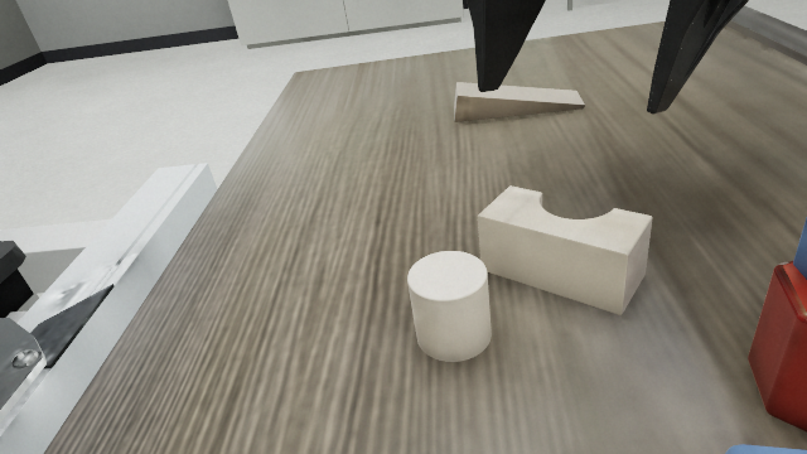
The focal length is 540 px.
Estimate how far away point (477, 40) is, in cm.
23.8
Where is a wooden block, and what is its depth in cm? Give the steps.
Location: (566, 255)
Endpoints: (479, 231), (645, 267)
Size in the image = √((645 − 479)² + (267 − 231)²) = 170 px
Actual size ≈ 6.6 cm
Depth = focal length × actual size ÷ size in the image = 540 × 6.6 ÷ 170 = 21.0 cm
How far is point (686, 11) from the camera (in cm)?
17.5
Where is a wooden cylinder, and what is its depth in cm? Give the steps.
Location: (444, 280)
Endpoints: (445, 251), (453, 361)
Size in the image = √((453 − 445)² + (361 − 251)²) = 110 px
Actual size ≈ 4.1 cm
Depth = focal length × actual size ÷ size in the image = 540 × 4.1 ÷ 110 = 20.1 cm
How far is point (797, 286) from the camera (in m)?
0.149
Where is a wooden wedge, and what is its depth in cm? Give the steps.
Location: (516, 104)
Endpoints: (453, 102), (582, 102)
Size in the image = 582 − 453 = 129 px
Actual size ≈ 9.0 cm
Depth = focal length × actual size ÷ size in the image = 540 × 9.0 ÷ 129 = 37.7 cm
